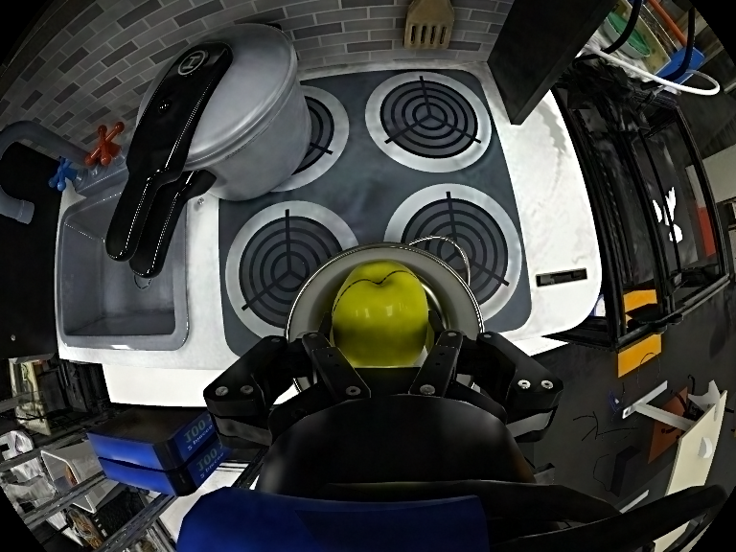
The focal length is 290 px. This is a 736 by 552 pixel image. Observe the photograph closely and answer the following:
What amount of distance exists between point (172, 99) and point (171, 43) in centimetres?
11.6

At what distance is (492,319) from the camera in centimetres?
21.8

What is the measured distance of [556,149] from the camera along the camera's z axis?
22.8cm

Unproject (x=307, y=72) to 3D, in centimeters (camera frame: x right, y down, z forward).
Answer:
(-6.2, -20.6, 24.2)

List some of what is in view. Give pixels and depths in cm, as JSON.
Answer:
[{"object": "wooden spatula", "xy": [438, 13], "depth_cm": 16.6}, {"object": "grey pot", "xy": [249, 176], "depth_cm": 19.0}]

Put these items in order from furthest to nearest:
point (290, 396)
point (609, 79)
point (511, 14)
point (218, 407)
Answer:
point (290, 396)
point (609, 79)
point (511, 14)
point (218, 407)

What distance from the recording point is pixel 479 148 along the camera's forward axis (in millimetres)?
229

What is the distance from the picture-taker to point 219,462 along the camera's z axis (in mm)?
799

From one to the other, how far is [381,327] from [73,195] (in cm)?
44.8

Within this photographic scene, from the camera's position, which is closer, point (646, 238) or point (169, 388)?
point (646, 238)

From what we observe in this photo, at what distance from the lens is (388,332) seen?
5.81 inches

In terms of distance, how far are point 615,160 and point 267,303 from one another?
498 millimetres

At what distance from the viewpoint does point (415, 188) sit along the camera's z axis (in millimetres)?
228

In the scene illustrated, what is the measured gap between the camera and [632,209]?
0.970ft

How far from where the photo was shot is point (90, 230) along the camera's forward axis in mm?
278

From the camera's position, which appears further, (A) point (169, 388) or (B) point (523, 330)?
(A) point (169, 388)

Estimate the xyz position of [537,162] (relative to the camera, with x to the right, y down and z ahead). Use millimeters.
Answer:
(159, -106, 227)

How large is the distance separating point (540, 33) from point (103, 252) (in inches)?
22.07
